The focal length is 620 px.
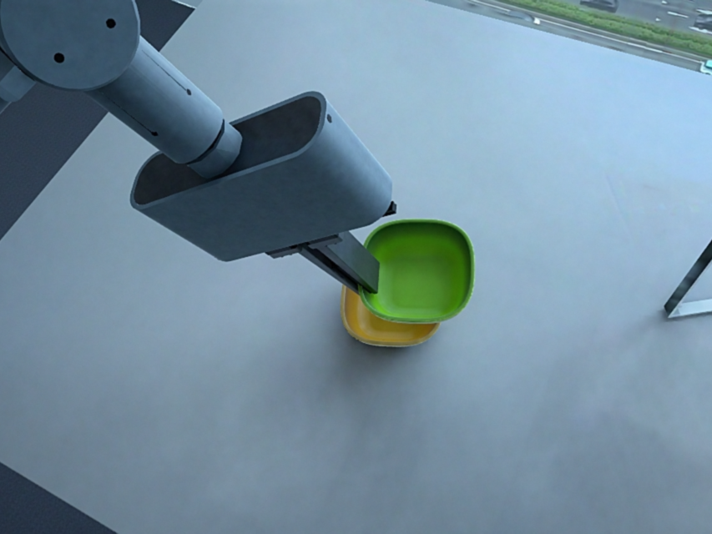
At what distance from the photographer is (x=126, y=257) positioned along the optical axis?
0.663 m

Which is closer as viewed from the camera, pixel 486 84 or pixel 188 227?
pixel 188 227

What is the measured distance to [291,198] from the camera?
384 mm

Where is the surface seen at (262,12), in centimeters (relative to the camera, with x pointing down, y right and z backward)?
(-33.7, -12.3, -82.1)

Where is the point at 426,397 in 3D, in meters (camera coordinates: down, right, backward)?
(0.118, 0.064, -0.560)

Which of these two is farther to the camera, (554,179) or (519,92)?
(519,92)

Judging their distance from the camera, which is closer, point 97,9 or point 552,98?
point 97,9

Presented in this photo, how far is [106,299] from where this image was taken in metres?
0.642

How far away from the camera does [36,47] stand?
23.1 cm

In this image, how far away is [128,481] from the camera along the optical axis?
0.553 metres

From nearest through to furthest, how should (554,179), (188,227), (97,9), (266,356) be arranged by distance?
(97,9), (188,227), (266,356), (554,179)

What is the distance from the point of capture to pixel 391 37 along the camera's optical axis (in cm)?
77.6

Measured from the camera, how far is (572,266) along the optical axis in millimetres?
606

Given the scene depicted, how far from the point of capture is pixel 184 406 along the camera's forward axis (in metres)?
0.580

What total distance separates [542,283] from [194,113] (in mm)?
386

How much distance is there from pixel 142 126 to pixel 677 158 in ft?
1.822

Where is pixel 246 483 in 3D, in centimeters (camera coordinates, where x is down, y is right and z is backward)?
(18.9, -9.5, -54.2)

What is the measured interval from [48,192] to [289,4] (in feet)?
1.268

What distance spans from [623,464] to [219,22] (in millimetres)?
701

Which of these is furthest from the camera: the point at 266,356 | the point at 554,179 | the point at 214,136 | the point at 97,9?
the point at 554,179

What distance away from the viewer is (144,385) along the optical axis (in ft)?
1.947

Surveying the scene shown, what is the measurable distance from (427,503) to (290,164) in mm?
321

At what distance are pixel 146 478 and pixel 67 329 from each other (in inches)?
7.12
